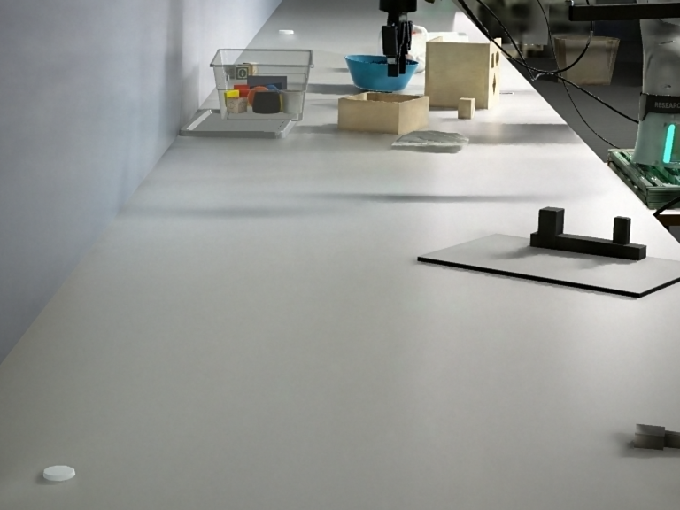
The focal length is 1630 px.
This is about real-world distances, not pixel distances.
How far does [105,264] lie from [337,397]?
59.3cm

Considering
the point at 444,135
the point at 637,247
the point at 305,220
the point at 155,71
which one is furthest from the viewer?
the point at 444,135

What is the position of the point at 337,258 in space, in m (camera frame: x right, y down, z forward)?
(-0.003, 0.005, 2.012)

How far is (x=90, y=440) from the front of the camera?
1323 mm

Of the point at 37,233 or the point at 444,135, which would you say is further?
the point at 444,135

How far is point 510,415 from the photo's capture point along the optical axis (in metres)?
1.408

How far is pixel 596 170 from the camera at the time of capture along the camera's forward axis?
8.917ft

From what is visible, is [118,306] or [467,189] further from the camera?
[467,189]

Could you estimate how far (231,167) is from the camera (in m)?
2.684

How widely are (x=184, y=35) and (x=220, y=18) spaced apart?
32.28 inches

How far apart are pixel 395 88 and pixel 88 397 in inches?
95.43

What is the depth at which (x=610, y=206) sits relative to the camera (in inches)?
94.21

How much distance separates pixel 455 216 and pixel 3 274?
0.901m

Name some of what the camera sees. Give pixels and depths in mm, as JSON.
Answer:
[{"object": "light wood box", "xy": [381, 104], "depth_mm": 3103}, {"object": "plastic bag", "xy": [421, 138], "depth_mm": 3022}, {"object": "blue bowl", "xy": [379, 77], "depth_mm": 3749}, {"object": "clear plastic bin", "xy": [255, 79], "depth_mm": 3134}]

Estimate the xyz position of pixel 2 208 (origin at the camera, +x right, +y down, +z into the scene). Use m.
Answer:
(-0.318, -0.044, 1.527)

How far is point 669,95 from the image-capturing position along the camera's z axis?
3237mm

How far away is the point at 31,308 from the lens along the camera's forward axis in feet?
5.501

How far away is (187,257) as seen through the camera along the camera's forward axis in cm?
200.8
